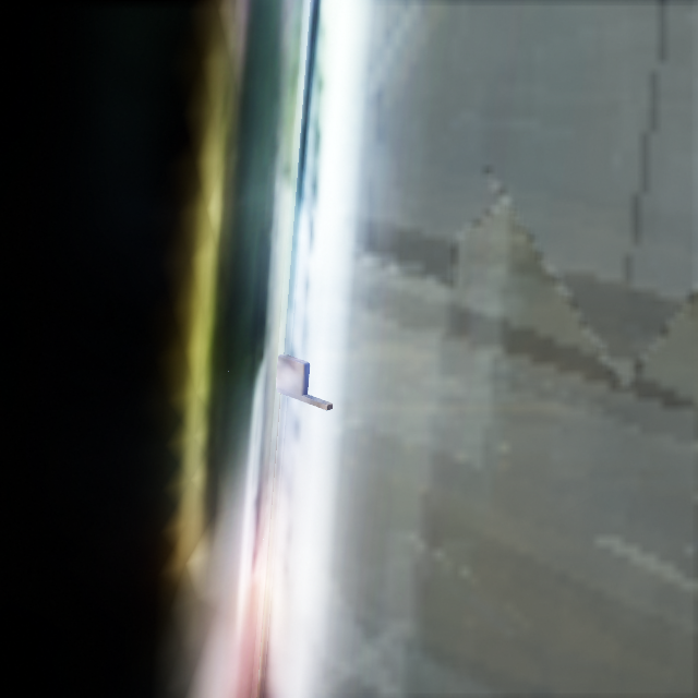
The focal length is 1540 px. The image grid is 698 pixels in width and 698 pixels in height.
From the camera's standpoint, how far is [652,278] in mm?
763

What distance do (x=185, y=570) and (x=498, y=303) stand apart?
0.834 feet

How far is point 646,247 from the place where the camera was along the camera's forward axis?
0.76m

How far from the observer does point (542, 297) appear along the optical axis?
0.81 m

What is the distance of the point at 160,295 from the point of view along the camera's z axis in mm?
839

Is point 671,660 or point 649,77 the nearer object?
point 649,77

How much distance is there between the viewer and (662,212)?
753mm

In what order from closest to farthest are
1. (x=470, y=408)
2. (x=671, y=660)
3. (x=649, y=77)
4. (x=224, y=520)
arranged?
(x=649, y=77)
(x=671, y=660)
(x=470, y=408)
(x=224, y=520)

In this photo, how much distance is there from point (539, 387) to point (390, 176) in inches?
5.74

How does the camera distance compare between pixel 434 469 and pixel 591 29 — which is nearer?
pixel 591 29

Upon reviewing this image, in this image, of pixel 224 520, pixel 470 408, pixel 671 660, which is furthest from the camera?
pixel 224 520

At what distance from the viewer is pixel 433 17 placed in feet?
2.69

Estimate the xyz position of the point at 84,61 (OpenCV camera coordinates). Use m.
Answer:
(-0.130, -0.141, 0.755)

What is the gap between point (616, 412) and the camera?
791mm

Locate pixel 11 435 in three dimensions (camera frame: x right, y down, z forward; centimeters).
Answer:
(-17.2, 4.4, 78.1)

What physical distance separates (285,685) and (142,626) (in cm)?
13.1

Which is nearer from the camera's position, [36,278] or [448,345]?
[36,278]

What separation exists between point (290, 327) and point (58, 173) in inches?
8.36

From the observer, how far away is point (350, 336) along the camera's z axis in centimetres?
89.8

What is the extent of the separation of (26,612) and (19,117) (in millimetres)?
268

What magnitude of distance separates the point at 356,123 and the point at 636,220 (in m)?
0.18

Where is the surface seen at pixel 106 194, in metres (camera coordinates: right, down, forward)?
(-0.125, -0.079, 0.789)

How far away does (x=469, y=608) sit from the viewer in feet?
2.88
